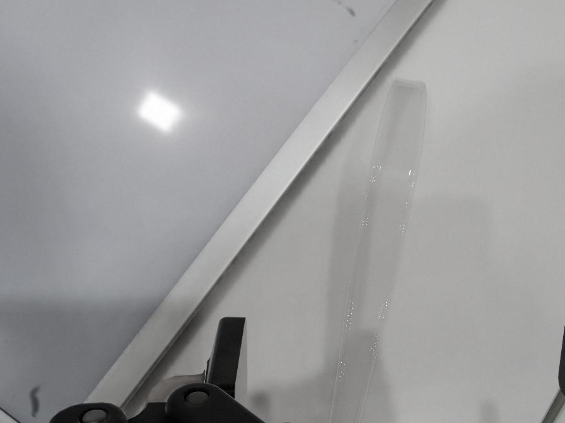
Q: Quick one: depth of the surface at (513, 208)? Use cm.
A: 26.2 cm
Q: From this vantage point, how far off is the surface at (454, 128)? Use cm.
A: 26.3 cm
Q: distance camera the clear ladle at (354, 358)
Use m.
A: 0.231 m
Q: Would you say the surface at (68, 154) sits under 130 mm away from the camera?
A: no
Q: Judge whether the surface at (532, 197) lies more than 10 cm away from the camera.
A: yes
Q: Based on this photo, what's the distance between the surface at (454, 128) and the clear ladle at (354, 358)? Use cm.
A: 11.3 cm
